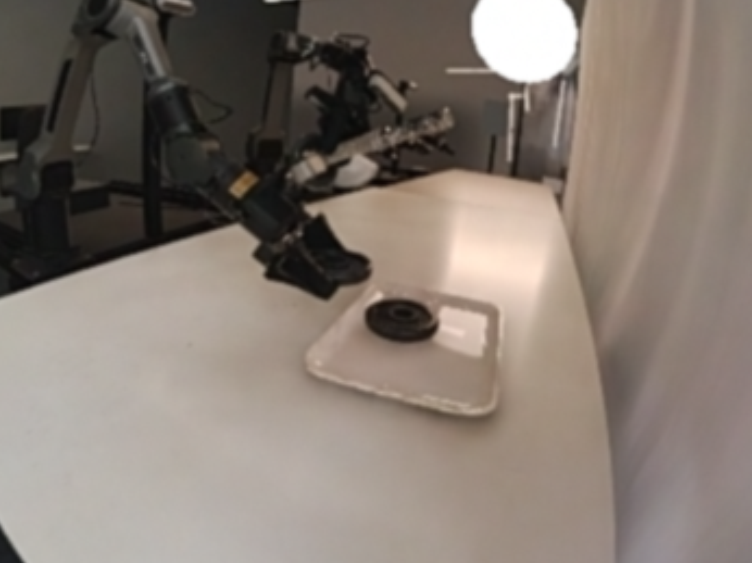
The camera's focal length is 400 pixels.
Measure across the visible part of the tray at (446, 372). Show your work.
Physical size ≈ 19.7 cm
Opposite edges: (328, 328), (501, 364)
Size in pixels = √((501 - 328)² + (364 - 328)²) = 177 px
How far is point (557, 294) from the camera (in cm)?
62.9
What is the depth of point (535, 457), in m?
0.277
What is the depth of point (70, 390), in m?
0.294
